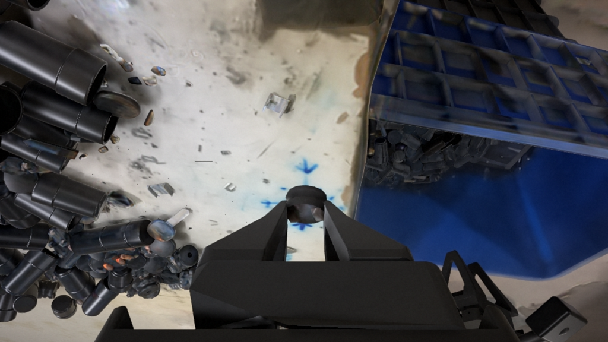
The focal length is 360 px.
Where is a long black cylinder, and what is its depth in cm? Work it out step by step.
Location: (79, 241)
Opposite edges: (109, 225), (113, 250)
Size in the image = √((113 - 109)² + (250 - 225)²) = 25 px
Physical size ≈ 2.2 cm
Depth = focal length × physical size / size in the image = 360 × 2.2 / 25 = 31.7 cm
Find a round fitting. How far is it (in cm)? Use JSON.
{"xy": [307, 204], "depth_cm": 16.8}
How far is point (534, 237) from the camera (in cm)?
79.0
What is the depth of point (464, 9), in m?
0.752
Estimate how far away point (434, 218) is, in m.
0.777
